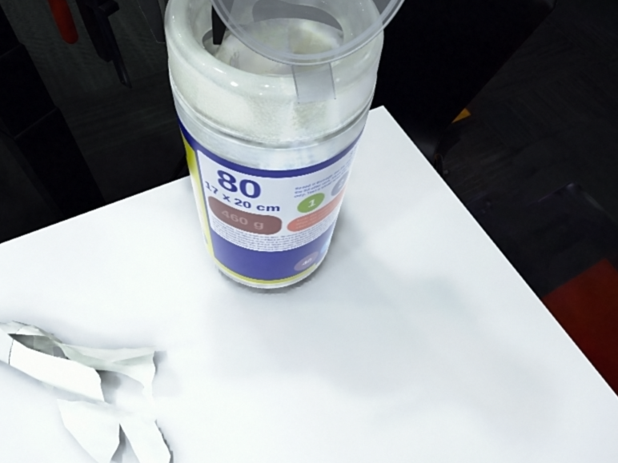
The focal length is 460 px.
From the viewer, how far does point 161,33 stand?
0.212 m

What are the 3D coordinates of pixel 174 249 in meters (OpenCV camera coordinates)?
(-0.118, 0.016, 0.405)

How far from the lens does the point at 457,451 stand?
34.6 cm

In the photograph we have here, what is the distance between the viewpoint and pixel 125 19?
1.618m

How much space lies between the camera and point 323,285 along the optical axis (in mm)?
403

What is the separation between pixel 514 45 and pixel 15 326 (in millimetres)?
650

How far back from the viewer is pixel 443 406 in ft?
1.187

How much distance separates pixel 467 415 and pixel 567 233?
1.190m

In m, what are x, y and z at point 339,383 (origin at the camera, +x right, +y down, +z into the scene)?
(0.024, 0.121, 0.362)

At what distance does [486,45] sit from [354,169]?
337 mm

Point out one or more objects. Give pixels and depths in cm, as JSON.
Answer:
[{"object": "wipes bottle", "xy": [283, 197], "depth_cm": 25.9}, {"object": "white tissue", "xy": [20, 349], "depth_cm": 32.0}]

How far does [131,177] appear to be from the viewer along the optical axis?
1301mm

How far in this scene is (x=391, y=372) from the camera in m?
0.371

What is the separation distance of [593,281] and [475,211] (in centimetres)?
36.9

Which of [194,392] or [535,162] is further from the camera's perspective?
[535,162]

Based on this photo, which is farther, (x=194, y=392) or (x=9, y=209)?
(x=9, y=209)

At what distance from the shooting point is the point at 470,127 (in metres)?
1.529

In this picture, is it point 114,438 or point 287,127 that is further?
point 114,438
